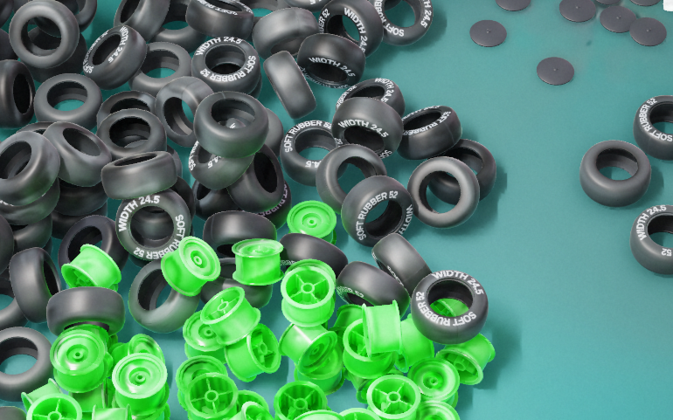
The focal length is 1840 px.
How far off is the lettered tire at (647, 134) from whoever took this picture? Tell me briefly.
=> Around 1.3 m.
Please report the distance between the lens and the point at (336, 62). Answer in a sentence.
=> It's roughly 1.3 m from the lens.
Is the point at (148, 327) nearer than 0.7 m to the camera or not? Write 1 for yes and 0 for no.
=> 0
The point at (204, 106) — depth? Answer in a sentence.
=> It's about 1.2 m away.
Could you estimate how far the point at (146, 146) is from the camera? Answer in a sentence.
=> I'd say 1.3 m.
